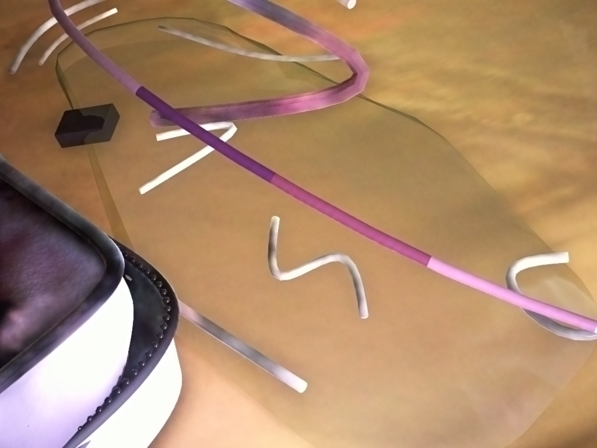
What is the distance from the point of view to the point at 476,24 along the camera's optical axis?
15.87 inches

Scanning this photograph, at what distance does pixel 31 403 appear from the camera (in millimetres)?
270

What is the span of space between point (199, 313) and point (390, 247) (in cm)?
5.9

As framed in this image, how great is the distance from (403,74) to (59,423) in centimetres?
16.4

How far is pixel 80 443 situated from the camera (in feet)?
0.910

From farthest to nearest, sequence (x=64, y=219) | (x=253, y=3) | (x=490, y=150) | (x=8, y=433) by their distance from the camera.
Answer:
(x=490, y=150), (x=253, y=3), (x=64, y=219), (x=8, y=433)

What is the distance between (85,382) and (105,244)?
0.029 meters

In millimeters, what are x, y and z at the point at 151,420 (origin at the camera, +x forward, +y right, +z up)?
(303, -33, -44)

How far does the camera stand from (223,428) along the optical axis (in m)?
0.313

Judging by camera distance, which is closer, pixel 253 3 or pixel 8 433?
pixel 8 433

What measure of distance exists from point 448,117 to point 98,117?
9.6 centimetres

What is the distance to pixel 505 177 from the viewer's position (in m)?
0.359

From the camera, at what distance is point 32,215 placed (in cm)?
30.0

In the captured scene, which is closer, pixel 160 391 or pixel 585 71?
pixel 160 391

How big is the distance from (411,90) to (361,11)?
4.0 centimetres

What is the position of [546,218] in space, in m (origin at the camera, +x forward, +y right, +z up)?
(0.347, 0.064, 0.001)

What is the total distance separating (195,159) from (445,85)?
88 mm

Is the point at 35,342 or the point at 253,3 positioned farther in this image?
the point at 253,3

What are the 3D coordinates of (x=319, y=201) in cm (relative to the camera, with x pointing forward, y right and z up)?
(27.2, 0.4, 0.4)

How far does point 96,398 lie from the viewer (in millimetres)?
280

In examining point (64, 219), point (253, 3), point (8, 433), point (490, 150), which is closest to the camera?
point (8, 433)

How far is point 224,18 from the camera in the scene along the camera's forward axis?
0.417 metres

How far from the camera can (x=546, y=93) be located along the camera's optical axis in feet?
1.245
